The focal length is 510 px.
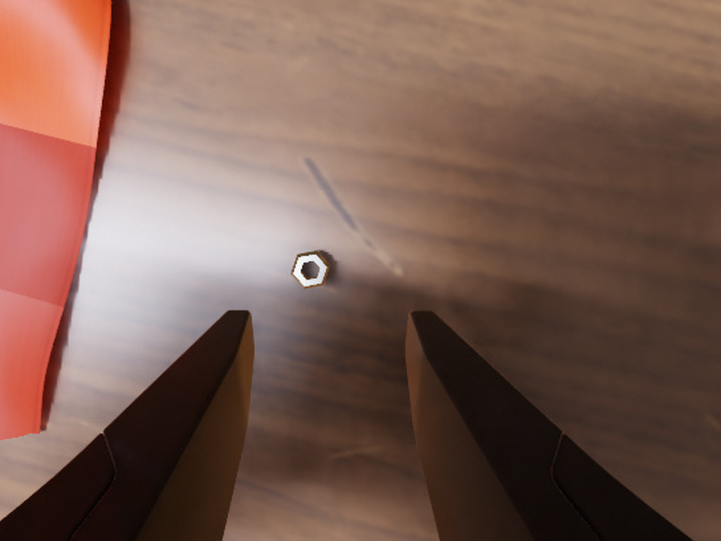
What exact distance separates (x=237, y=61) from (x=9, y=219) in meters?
0.071

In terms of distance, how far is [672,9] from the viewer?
0.129m

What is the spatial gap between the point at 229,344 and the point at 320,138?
67mm

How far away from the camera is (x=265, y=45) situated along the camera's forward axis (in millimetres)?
124

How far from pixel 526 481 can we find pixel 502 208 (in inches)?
3.44

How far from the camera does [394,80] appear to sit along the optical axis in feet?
0.415

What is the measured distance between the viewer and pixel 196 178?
0.413 ft

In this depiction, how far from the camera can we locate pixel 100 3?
0.370 feet

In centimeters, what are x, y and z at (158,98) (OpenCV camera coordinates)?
(-5.1, -4.3, 12.3)

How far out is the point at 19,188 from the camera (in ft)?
0.403

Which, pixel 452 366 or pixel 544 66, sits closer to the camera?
pixel 452 366

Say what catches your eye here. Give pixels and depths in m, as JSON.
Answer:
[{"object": "red ribbon", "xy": [36, 196], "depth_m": 0.123}, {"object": "hex nut", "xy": [300, 257], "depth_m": 0.125}]

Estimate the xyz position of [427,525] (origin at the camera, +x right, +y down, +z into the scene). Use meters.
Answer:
(0.017, 0.067, 0.139)

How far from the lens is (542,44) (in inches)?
5.04

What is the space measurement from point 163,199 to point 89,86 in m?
0.031

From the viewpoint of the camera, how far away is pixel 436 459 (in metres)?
0.076
